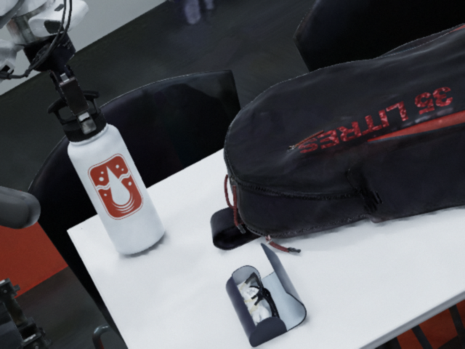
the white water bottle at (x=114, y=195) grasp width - 0.3 ft
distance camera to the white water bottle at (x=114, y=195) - 8.0 ft
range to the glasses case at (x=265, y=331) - 7.0 ft
